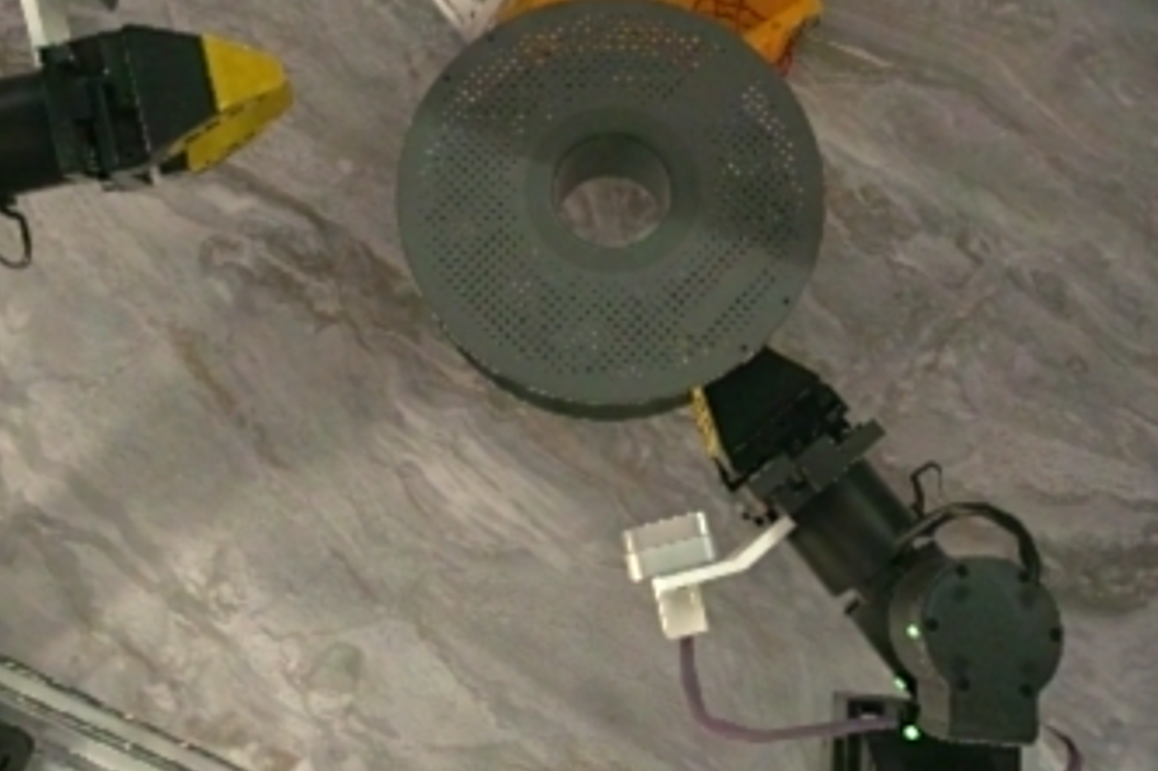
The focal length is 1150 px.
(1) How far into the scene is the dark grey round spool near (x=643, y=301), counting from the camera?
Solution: In this image, the depth of the dark grey round spool near (x=643, y=301) is roughly 51.7 cm.
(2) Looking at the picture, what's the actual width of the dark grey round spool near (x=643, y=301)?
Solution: Width-wise, the dark grey round spool near (x=643, y=301) comes in at 20.1 cm.
